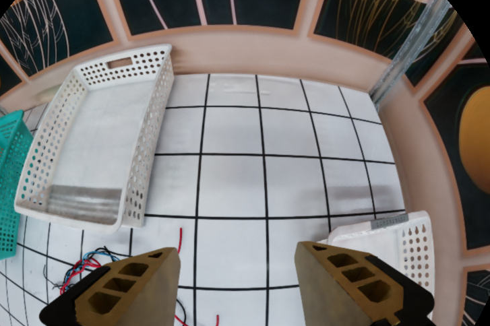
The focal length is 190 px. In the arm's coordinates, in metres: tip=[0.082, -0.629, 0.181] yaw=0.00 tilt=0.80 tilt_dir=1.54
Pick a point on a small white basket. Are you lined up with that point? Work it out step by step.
Small white basket: pixel (381, 237)
Spot straight below the gripper: (231, 250)
Offset right in the image ≈ 0.257 m
Offset up in the image ≈ -0.008 m (measured parallel to the ground, though from here the point appears above the landing spot)
Image right, in the arm's axes = (cos(yaw), sin(yaw)) = (cos(0.00), sin(0.00)) = (1.000, 0.000)
Image up, in the arm's axes = (-sin(yaw), cos(yaw)) = (0.000, 1.000)
Move = offset right × image right + offset up × image up = 0.257 × (1.000, 0.000) + (-0.008) × (0.000, 1.000) = (0.257, -0.008) m
Target = tip + move = (0.082, -0.629) + (0.257, -0.008) = (0.339, -0.637) m
Distance to move = √(0.257² + (-0.008)²) = 0.257 m
Lined up (within 0.02 m)? 0.257 ≥ 0.02, so no
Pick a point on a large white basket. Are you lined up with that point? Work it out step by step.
Large white basket: pixel (124, 124)
Spot straight below the gripper: (231, 250)
Offset right in the image ≈ -0.196 m
Offset up in the image ≈ 0.216 m
Image right, in the arm's axes = (cos(yaw), sin(yaw)) = (cos(0.00), sin(0.00)) = (1.000, 0.000)
Image up, in the arm's axes = (-sin(yaw), cos(yaw)) = (0.000, 1.000)
Move = offset right × image right + offset up × image up = -0.196 × (1.000, 0.000) + 0.216 × (0.000, 1.000) = (-0.196, 0.216) m
Target = tip + move = (0.082, -0.629) + (-0.196, 0.216) = (-0.114, -0.413) m
Distance to move = √((-0.196)² + 0.216²) = 0.292 m
Lined up (within 0.02 m)? 0.292 ≥ 0.02, so no
